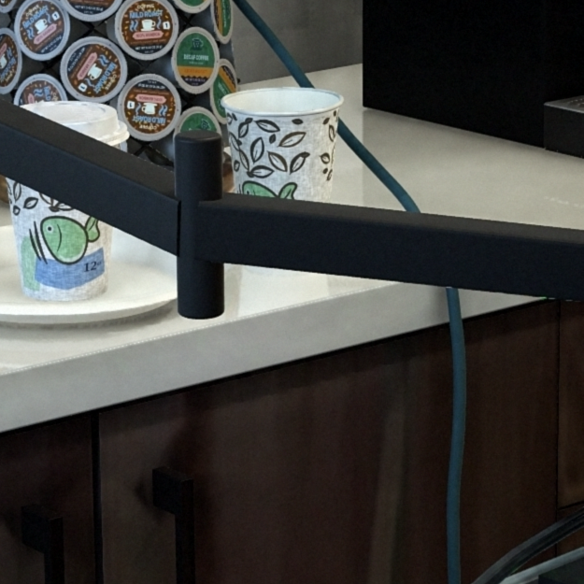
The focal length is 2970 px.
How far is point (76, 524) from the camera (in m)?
1.96
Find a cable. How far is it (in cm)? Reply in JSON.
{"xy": [453, 294], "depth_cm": 208.0}
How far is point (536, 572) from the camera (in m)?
1.62
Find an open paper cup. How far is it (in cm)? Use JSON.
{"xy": [268, 121], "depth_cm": 207.5}
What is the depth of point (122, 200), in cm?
113.6
